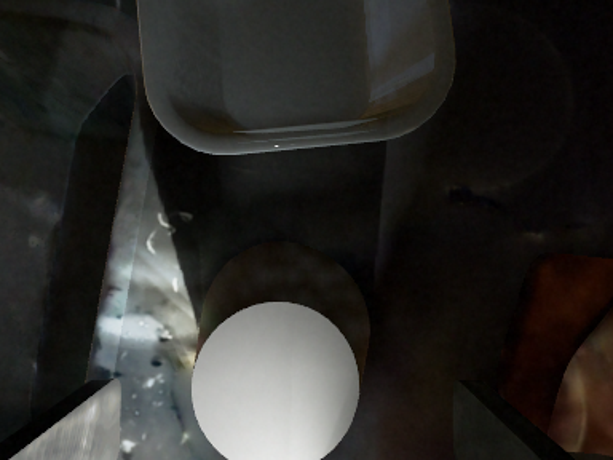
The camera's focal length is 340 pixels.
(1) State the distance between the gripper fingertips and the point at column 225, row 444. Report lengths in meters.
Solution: I estimate 0.032m.
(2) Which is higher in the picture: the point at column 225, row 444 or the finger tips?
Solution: In the picture, the finger tips appear higher than the point at column 225, row 444.
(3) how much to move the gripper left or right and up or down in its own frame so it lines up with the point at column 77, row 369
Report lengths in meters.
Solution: You'd move 0.187m to the left and 0.066m down.
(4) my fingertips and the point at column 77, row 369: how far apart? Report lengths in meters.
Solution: Distance is 0.276m.
